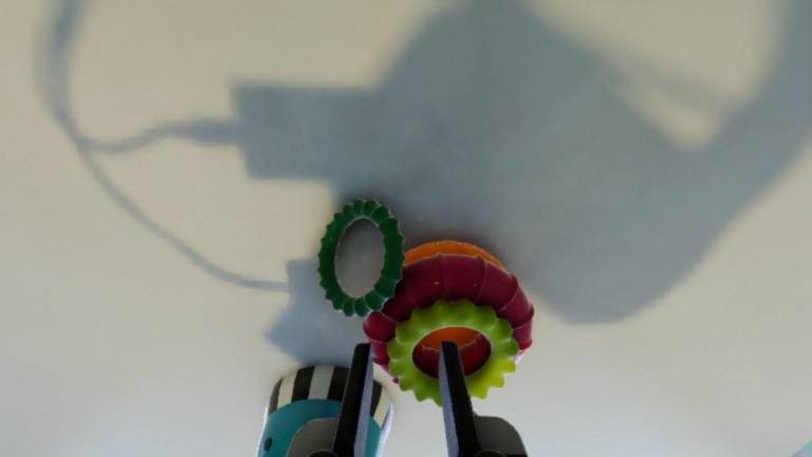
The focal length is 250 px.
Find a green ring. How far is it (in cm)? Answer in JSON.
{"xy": [381, 286], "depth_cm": 11.9}
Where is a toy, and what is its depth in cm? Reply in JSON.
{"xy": [287, 388], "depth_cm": 19.3}
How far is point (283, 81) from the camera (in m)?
0.129
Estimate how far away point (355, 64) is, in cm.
12.7
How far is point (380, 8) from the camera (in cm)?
11.9
